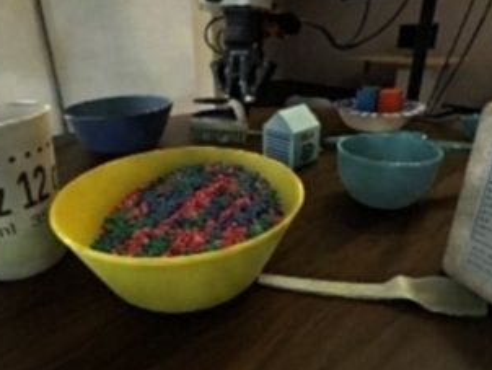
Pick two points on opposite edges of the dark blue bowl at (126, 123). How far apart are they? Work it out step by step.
Physical span ≈ 14.0 cm
Opposite edges: (72, 128), (167, 121)
Span in the image = √((167 − 72)² + (128 − 121)²) = 95 px
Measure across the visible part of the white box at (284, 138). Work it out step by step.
Physical span ≈ 6.8 cm
Opposite edges: (263, 138), (318, 138)
Span in the image = 318 − 263 = 55 px
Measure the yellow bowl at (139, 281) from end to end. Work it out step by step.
Physical span ≈ 14.2 cm
Opposite edges: (52, 229), (286, 229)
Span in the image = 286 − 52 = 234 px
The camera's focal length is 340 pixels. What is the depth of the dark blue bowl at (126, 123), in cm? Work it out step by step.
Depth = focal length × physical span ÷ span in the image = 340 × 14.0 ÷ 95 = 50.1 cm
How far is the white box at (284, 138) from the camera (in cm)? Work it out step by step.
Depth = focal length × physical span ÷ span in the image = 340 × 6.8 ÷ 55 = 42.0 cm
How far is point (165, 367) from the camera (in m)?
0.185
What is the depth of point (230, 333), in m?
0.204
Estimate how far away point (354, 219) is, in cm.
31.6
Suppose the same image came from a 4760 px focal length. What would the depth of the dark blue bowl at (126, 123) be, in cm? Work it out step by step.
Depth = focal length × physical span ÷ span in the image = 4760 × 14.0 ÷ 95 = 701.5 cm
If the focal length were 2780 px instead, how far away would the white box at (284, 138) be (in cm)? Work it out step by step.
Depth = focal length × physical span ÷ span in the image = 2780 × 6.8 ÷ 55 = 343.7 cm
